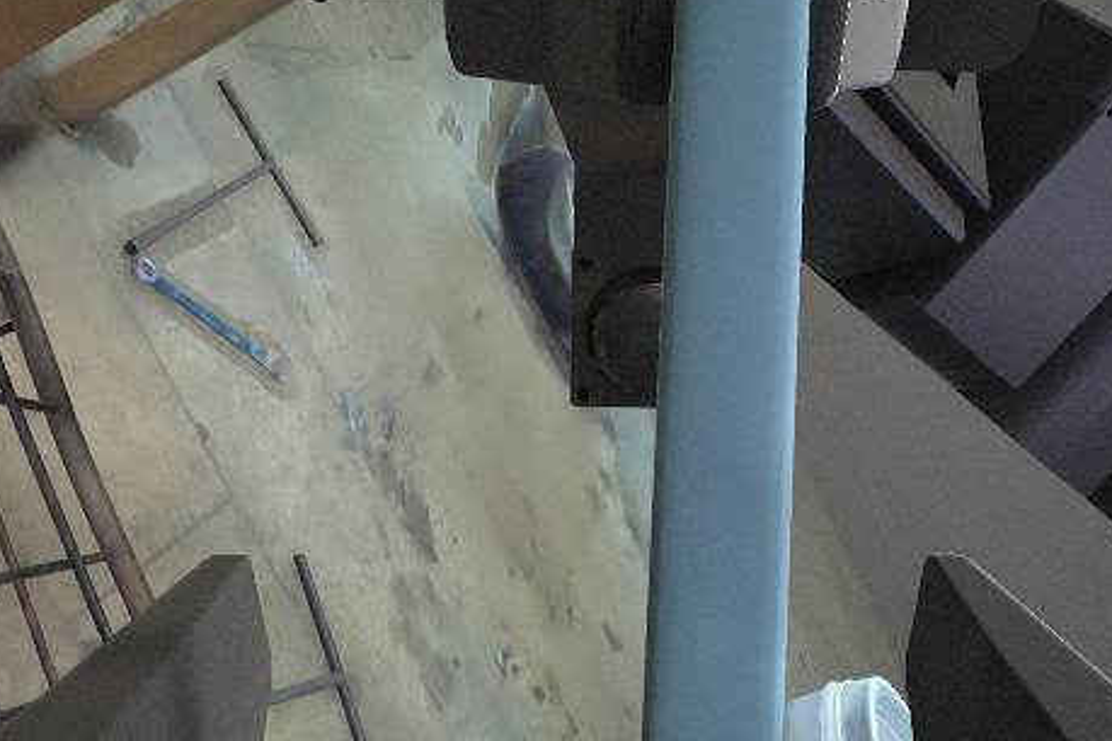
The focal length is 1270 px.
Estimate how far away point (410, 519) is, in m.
1.096
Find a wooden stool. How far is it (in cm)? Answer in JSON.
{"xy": [119, 73], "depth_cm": 83.8}
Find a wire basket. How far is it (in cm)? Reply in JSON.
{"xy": [127, 565], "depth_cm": 36.8}
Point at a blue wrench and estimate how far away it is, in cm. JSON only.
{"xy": [270, 364], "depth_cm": 97.1}
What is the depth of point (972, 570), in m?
0.096
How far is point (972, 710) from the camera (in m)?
0.088
